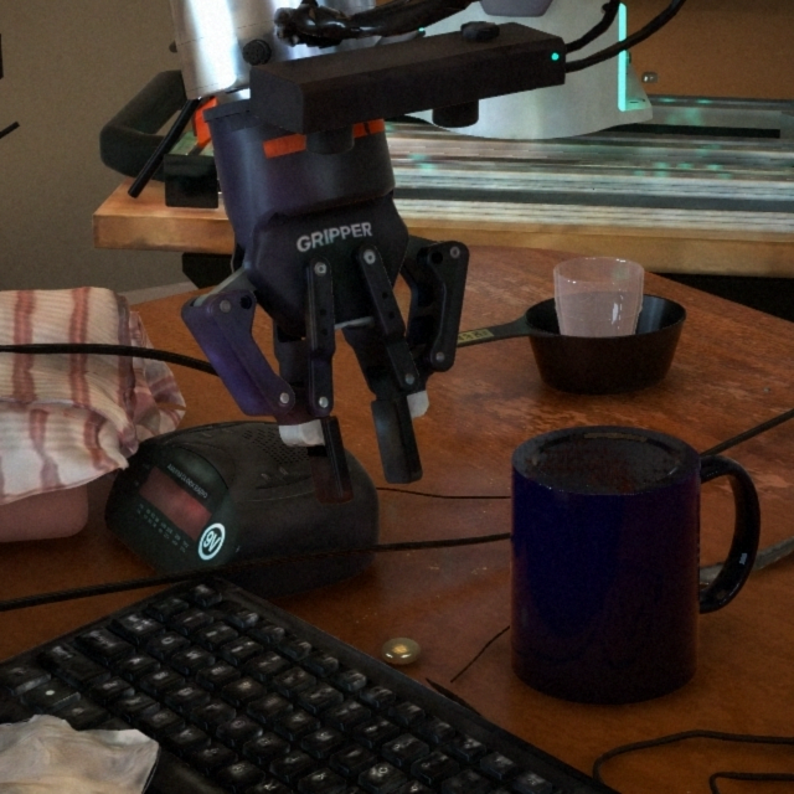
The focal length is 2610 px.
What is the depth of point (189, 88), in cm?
111.3
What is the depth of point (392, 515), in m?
1.309
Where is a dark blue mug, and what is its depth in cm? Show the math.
Location: (571, 531)
Endpoints: (635, 428), (635, 703)
Apparent size = 703 − 428 = 275 px
True size ≈ 12.0 cm
Depth = focal length × true size / apparent size = 2610 × 12.0 / 275 = 113.9 cm
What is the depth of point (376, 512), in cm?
123.6
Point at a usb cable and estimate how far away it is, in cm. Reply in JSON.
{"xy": [741, 737], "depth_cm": 106.9}
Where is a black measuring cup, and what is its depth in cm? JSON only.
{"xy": [568, 366], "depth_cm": 145.5}
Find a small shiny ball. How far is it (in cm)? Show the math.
Location: (405, 654)
Endpoints: (381, 650), (420, 650)
Apparent size = 420 − 381 = 39 px
True size ≈ 1.7 cm
Depth = focal length × true size / apparent size = 2610 × 1.7 / 39 = 113.8 cm
